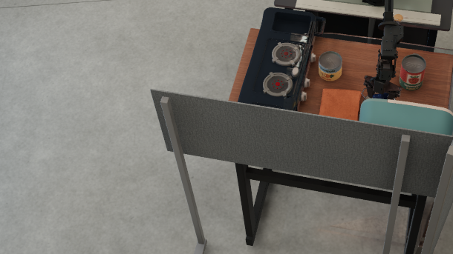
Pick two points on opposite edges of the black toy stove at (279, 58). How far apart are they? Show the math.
True span ≈ 16.7 cm
Endpoints: (253, 51), (309, 66)
Span in pixels = √((309 - 253)² + (66 - 51)²) = 58 px
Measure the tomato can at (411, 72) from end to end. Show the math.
True span ≈ 10.5 cm
Endpoints: (408, 90), (416, 53)
Span in pixels = √((416 - 408)² + (90 - 53)²) = 38 px
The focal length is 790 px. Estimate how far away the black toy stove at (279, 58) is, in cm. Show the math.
Distance from the camera = focal length × true span / span in pixels = 790 × 16.7 / 58 = 227.5 cm
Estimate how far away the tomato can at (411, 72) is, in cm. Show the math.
Distance from the camera = focal length × true span / span in pixels = 790 × 10.5 / 38 = 218.3 cm
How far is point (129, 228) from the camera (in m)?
2.797
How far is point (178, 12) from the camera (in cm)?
338.0
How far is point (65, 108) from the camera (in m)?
3.140
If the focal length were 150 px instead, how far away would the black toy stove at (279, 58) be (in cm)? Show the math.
Distance from the camera = focal length × true span / span in pixels = 150 × 16.7 / 58 = 43.2 cm
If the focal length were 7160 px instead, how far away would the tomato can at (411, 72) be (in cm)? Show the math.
Distance from the camera = focal length × true span / span in pixels = 7160 × 10.5 / 38 = 1978.4 cm
